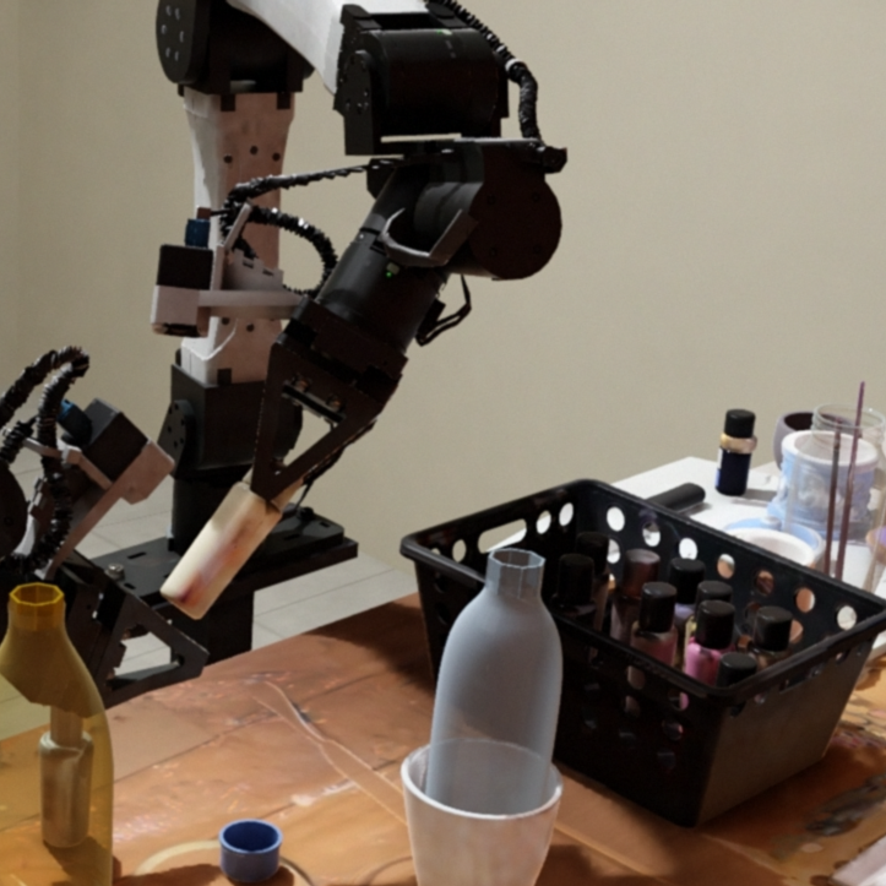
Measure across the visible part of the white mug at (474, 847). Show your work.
Real size ≈ 7.0 cm
Edge pixels: (409, 838), (545, 858)
Apparent size = √((545 − 409)² + (858 − 838)²) = 137 px
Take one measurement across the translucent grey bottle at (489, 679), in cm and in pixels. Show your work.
Real size ≈ 6.1 cm
Edge pixels: (440, 673), (561, 690)
Apparent size = √((561 − 440)² + (690 − 673)²) = 122 px
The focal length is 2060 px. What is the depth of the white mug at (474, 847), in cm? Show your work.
Depth = focal length × real size / apparent size = 2060 × 7.0 / 137 = 105.3 cm
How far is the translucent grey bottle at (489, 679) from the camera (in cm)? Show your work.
Depth = focal length × real size / apparent size = 2060 × 6.1 / 122 = 103.0 cm
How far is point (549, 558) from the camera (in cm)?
139.3
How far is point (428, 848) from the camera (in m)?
1.046
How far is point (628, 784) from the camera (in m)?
1.219
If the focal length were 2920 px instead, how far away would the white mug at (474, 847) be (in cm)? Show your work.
Depth = focal length × real size / apparent size = 2920 × 7.0 / 137 = 149.2 cm
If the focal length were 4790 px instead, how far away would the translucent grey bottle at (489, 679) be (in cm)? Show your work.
Depth = focal length × real size / apparent size = 4790 × 6.1 / 122 = 239.5 cm
